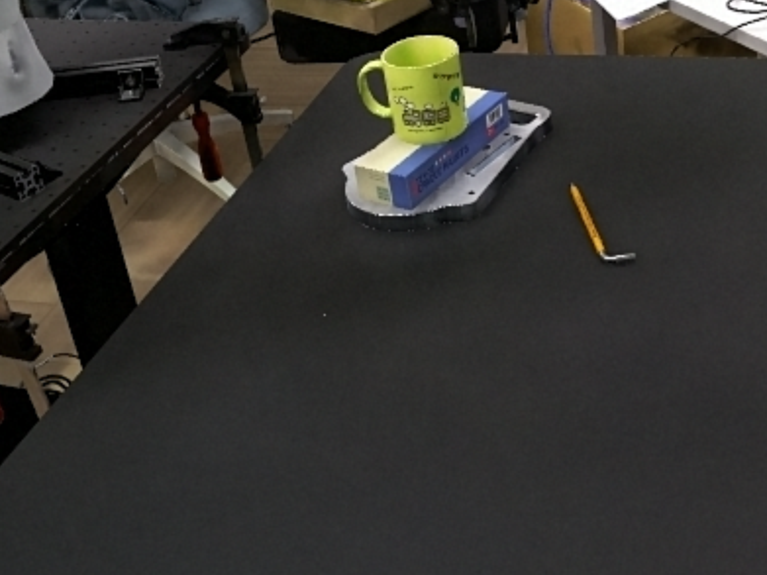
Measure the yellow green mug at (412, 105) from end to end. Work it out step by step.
Actual size ≈ 12.3 cm
Edge pixels: (404, 39), (418, 145)
Size in pixels = sqrt((418 - 404)^2 + (145 - 39)^2) = 107 px
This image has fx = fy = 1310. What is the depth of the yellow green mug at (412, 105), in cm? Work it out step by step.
Depth = focal length * actual size / size in pixels = 1310 * 12.3 / 107 = 150.6 cm
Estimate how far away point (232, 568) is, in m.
1.024
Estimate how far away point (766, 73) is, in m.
1.609
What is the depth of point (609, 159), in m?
1.486
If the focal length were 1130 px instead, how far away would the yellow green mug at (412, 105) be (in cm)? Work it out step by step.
Depth = focal length * actual size / size in pixels = 1130 * 12.3 / 107 = 129.9 cm
